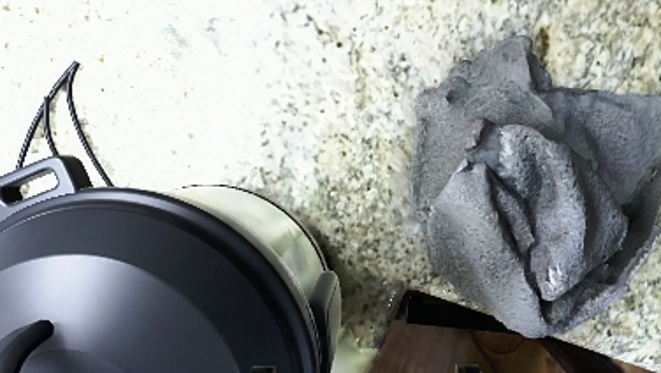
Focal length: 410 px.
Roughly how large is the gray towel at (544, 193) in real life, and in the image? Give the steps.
Real size: about 27.0 cm
Edge pixels: (413, 140), (657, 239)
Size in the image = sqrt((657 - 413)^2 + (239 - 140)^2) = 263 px
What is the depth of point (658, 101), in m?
0.45
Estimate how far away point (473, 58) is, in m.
0.45
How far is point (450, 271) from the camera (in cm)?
45.0
